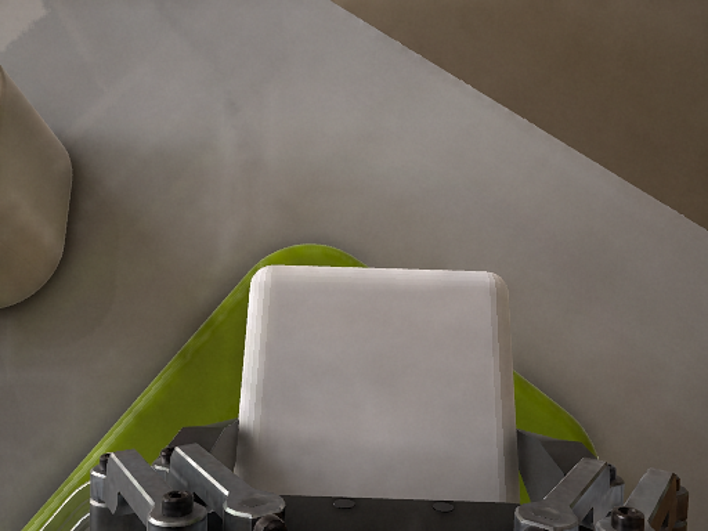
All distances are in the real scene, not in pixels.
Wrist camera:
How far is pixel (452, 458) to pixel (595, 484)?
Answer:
7.1cm
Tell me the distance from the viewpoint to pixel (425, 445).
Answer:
20.6cm
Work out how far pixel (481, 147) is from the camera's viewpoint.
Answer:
43.6cm
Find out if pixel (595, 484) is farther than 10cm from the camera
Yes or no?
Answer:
Yes
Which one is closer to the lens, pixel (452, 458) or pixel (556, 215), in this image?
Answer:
Pixel (452, 458)
